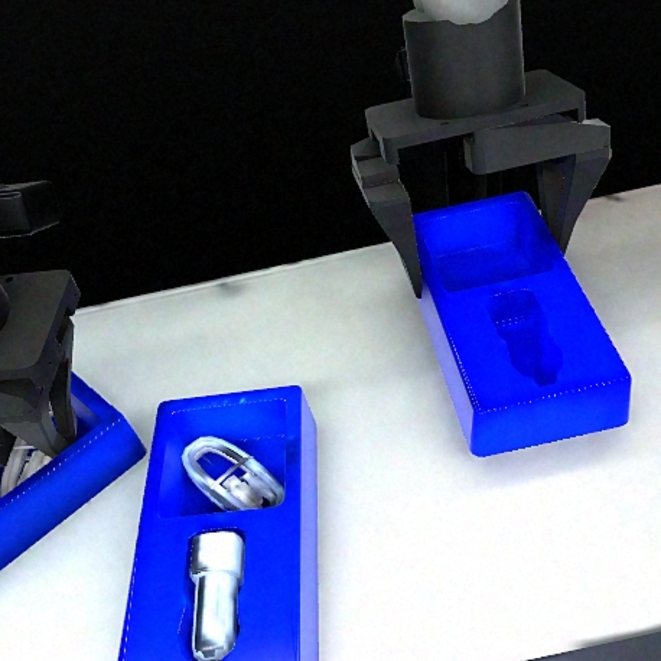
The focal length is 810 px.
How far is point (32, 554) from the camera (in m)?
0.41
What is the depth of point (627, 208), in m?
0.53
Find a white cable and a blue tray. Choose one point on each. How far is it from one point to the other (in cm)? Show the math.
White cable: at (261, 478), depth ≈ 40.6 cm
Blue tray: at (500, 384), depth ≈ 38.8 cm
Gap across the image ≈ 12.6 cm
Depth gap = 40.6 - 38.8 = 1.8 cm
Straight-line distance = sqrt(gap across the image^2 + depth gap^2) = sqrt(12.6^2 + 1.8^2) = 12.7 cm
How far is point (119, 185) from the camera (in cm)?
196.2
